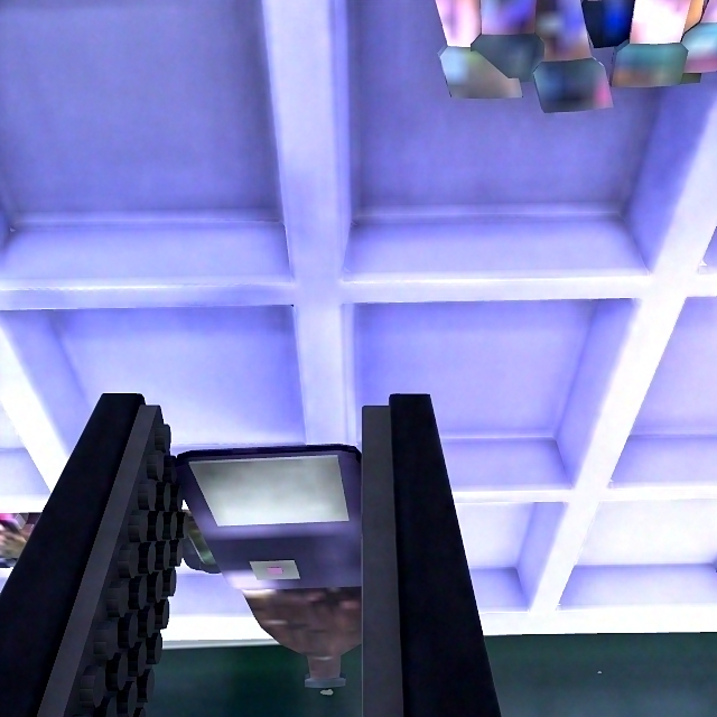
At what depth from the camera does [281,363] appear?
0.494ft

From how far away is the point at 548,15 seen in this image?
7.7cm

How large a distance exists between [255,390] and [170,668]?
183mm

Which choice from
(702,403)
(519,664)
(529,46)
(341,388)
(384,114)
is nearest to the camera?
(529,46)

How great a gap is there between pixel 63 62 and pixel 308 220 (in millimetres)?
39

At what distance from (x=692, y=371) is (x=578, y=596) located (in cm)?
8.3

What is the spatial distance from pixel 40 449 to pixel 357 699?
222mm

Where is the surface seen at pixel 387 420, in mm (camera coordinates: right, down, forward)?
(3, 7, 83)

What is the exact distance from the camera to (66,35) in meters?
0.102

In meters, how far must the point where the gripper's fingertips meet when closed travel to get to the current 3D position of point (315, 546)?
0.018

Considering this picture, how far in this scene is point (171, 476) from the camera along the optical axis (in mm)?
87

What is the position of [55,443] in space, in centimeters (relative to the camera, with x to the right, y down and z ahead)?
(-5.8, 1.6, 14.8)

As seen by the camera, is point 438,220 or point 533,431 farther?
point 533,431

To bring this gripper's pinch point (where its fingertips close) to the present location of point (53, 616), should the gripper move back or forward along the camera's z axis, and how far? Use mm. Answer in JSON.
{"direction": "back", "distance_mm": 27}

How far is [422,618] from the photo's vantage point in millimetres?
63

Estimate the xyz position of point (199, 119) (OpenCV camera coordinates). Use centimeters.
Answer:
(-2.3, -3.4, 11.1)

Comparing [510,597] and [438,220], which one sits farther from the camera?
[510,597]

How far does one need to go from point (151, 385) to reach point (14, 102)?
6.2cm

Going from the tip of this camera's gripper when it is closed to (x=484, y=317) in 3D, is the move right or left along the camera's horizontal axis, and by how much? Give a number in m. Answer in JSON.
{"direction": "right", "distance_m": 0.033}

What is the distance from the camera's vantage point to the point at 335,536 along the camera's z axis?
0.101 metres

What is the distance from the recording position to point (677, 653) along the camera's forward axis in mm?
292

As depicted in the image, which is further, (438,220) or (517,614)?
(517,614)

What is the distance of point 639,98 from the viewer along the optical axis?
0.361 feet

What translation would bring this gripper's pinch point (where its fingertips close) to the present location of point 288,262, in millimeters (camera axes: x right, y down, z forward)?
(-1, -28, 30)

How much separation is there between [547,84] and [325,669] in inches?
4.19

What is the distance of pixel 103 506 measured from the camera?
0.239ft

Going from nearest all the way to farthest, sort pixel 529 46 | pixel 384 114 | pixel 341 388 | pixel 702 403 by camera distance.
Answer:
pixel 529 46
pixel 384 114
pixel 341 388
pixel 702 403
